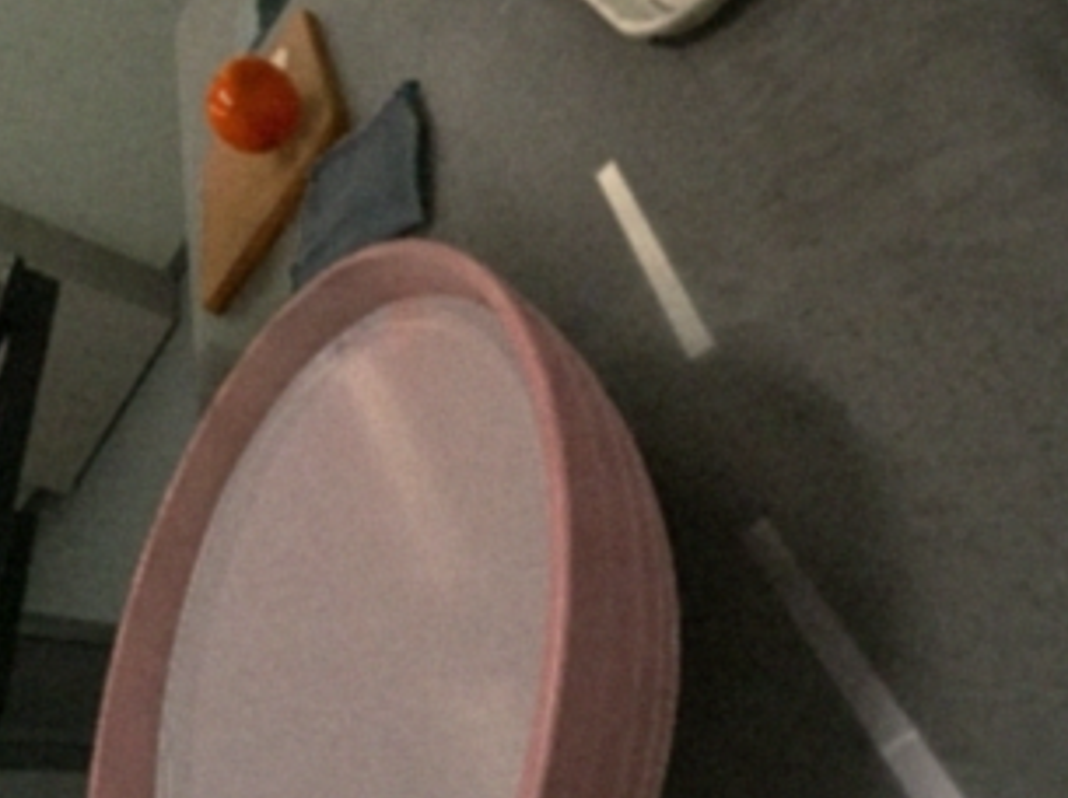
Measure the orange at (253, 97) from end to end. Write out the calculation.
Physical size ~ 7.3 cm
Edges: (253, 56), (253, 154)
Size in pixels = 154 - 56 = 98 px
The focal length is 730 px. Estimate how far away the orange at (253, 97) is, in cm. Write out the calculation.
Depth = focal length * physical size / size in pixels = 730 * 7.3 / 98 = 54.4 cm
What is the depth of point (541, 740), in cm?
12.1
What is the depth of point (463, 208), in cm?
38.8
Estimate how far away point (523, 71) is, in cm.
39.4
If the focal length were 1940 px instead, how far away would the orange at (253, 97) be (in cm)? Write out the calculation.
Depth = focal length * physical size / size in pixels = 1940 * 7.3 / 98 = 144.5 cm
